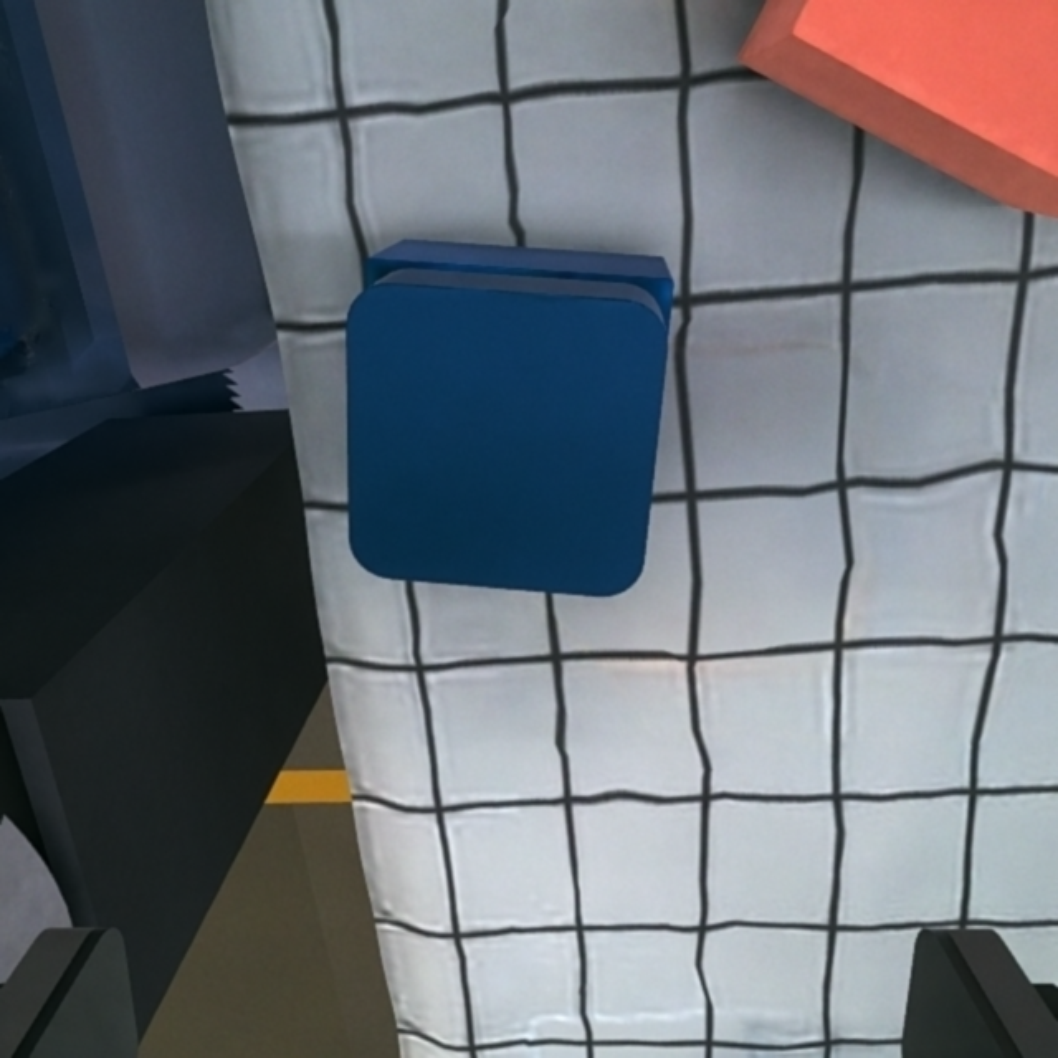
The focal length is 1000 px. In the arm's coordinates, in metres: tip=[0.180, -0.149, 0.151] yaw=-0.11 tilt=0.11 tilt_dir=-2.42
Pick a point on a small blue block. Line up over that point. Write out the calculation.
Small blue block: at (551, 465)
Going straight down, the gripper lands at: (569, 504)
Gap right in the picture ≈ -0.001 m
Gap up in the picture ≈ 0.029 m
Picture right, in the arm's axes = (cos(yaw), sin(yaw)) = (cos(-0.11), sin(-0.11)) = (0.994, -0.110)
Picture up, in the arm's axes = (-sin(yaw), cos(yaw)) = (0.110, 0.994)
Move = gap right * picture right + gap up * picture up = -0.001 * (0.994, -0.110) + 0.029 * (0.110, 0.994) = (0.002, 0.029) m
Goal = tip + move = (0.180, -0.149) + (0.002, 0.029) = (0.182, -0.120) m
Length of the move = sqrt(0.002^2 + 0.029^2) = 0.029 m
Lined up before the move (within 0.02 m)? 0.029 >= 0.02, so no
